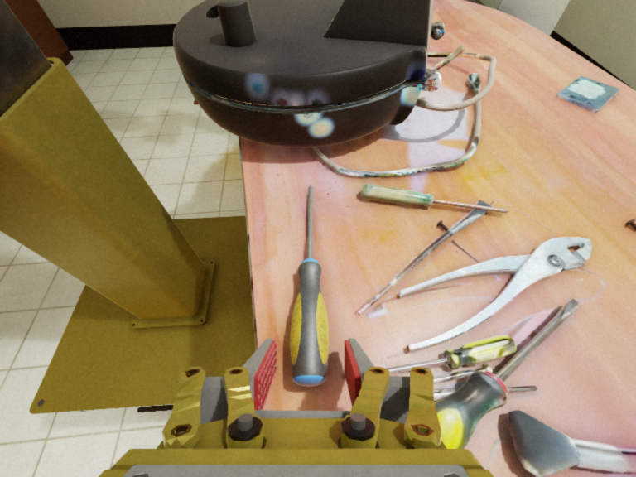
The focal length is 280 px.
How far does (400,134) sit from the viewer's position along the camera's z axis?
0.36m

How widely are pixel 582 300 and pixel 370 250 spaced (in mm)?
179

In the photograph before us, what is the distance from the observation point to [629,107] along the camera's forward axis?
39.7 centimetres

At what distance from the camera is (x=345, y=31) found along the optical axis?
0.29m

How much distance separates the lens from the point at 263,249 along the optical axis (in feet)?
0.87

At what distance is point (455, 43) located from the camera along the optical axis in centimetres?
52.0

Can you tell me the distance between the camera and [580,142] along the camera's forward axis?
35.3 cm

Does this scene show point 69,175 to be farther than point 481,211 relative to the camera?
Yes

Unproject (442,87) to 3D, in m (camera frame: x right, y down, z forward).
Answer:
(0.192, -0.233, 0.431)

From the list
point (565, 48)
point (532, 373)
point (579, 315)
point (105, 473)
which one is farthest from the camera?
point (565, 48)

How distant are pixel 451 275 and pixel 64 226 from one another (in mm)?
472

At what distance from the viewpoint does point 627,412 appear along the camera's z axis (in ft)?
0.62

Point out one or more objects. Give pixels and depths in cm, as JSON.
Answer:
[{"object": "beige-grey cord", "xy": [475, 80], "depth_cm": 41.5}, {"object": "silver pliers", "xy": [547, 255], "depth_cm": 24.7}, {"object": "green screwdriver", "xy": [421, 198], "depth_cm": 28.3}]

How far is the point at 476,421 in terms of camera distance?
0.17 m

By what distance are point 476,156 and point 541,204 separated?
90 mm

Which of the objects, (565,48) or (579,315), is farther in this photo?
(565,48)

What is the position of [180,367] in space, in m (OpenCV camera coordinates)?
(-0.308, 0.287, 0.623)

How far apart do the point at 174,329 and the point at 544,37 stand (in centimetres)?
99.2
